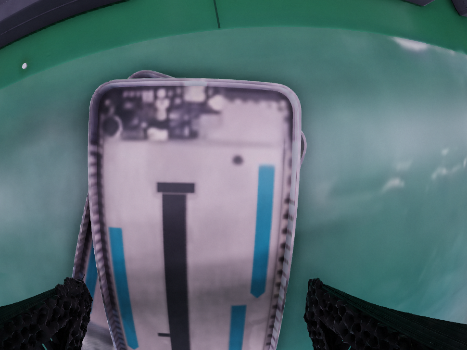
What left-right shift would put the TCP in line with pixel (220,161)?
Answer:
right 1.1 cm
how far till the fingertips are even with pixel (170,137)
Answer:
1.3 cm
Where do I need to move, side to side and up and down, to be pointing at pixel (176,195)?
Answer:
left 0.5 cm and up 4.1 cm
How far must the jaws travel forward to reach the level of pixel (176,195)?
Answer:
1.0 cm
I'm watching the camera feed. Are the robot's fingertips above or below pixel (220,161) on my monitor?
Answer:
below
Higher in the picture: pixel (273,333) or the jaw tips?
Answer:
the jaw tips
